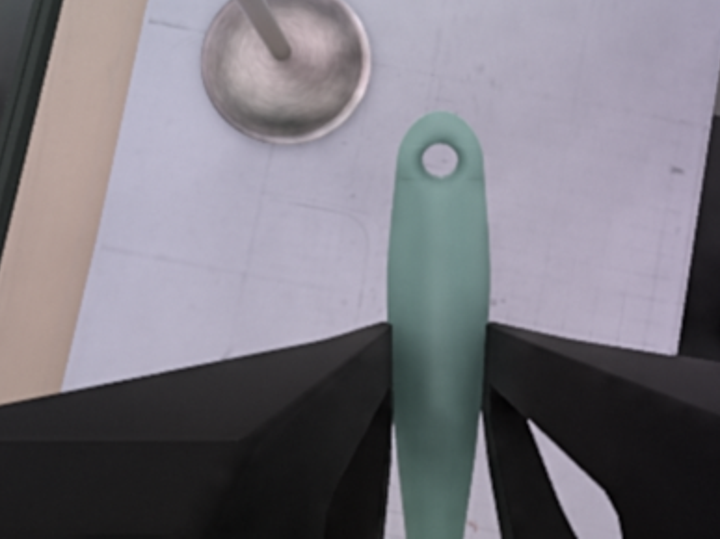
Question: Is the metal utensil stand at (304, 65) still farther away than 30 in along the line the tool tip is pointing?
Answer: No.

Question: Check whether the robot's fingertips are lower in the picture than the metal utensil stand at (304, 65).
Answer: Yes.

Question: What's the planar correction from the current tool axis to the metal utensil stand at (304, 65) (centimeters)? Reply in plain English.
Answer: The in-plane displacement from the gripper axis to the metal utensil stand at (304, 65) amounts to 9.6 cm left and 7.5 cm up.

